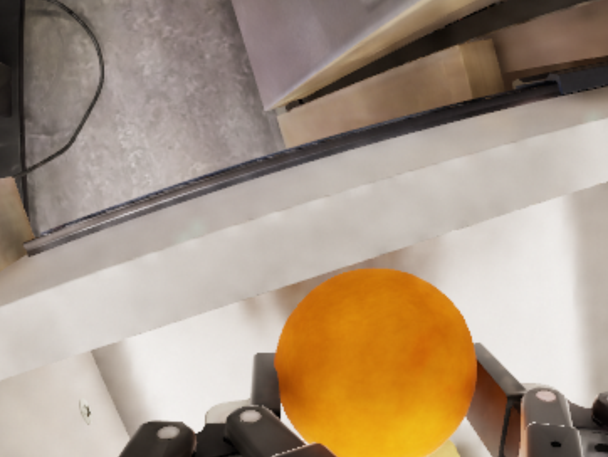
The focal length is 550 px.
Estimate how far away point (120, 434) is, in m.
0.190
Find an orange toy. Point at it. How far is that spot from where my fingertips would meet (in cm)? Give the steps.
Where the fingertips would meet: at (366, 370), depth ≈ 17.4 cm
Orange toy: at (410, 346), depth ≈ 13.1 cm
Forward = object depth - fingertip depth = 13.1 - 17.4 = -4.3 cm
Right of the fingertips ≈ 0.4 cm
Down from the fingertips ≈ -1.2 cm
Distance = √(forward² + right² + down²) = √((-4.3)² + 0.4² + (-1.2)²) = 4.5 cm
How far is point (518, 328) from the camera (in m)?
0.210
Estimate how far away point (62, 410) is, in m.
0.146
